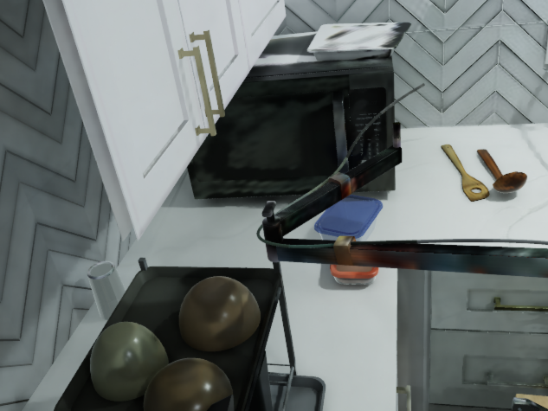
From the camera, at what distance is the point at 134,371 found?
0.668 metres

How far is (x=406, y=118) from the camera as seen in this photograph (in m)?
1.731

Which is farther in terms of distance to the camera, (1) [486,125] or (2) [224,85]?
(1) [486,125]

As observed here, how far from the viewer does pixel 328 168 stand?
1.383 meters

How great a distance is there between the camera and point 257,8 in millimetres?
1348

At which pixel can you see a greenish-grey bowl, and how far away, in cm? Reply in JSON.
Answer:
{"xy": [132, 355], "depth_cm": 66.9}

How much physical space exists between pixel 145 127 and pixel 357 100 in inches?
25.65

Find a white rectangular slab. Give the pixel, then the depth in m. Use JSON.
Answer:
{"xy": [337, 41], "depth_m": 1.368}

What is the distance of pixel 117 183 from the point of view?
0.706m

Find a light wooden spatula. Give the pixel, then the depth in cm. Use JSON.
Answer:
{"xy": [467, 179], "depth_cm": 143.3}

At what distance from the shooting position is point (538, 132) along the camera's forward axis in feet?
5.288

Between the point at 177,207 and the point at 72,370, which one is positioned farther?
the point at 177,207

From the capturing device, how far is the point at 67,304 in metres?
1.123

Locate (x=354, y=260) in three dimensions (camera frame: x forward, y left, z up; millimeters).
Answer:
(645, -92, -63)

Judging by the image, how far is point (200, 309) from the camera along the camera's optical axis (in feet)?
2.371

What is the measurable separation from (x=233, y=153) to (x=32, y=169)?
1.666ft

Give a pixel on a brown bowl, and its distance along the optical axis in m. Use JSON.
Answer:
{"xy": [215, 305], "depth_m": 0.721}

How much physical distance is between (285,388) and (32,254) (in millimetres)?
511

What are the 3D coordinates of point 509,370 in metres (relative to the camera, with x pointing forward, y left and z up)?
(1.390, -0.581, -0.408)

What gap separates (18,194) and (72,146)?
19.3cm

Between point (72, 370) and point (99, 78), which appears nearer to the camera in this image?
point (99, 78)
